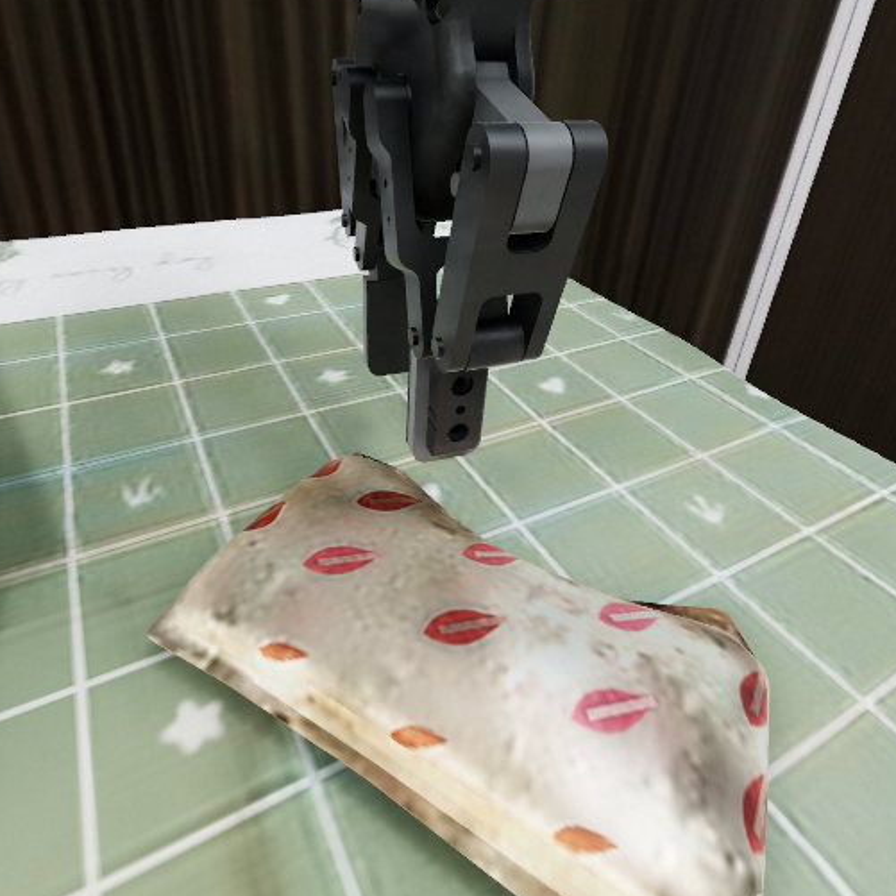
Planning a pinch grasp on the gold package at (421, 646): how wide is it? Reply in plain English.
Answer: The gold package at (421, 646): about 0.074 m.
What is the length of the gold package at (421, 646) at its widest or tallest, whichever is longer? Reply in plain English.
Answer: around 0.146 m
how far away is the gold package at (421, 646) from the camera in this shot
Reply in plain English.
Answer: 0.156 m, roughly.
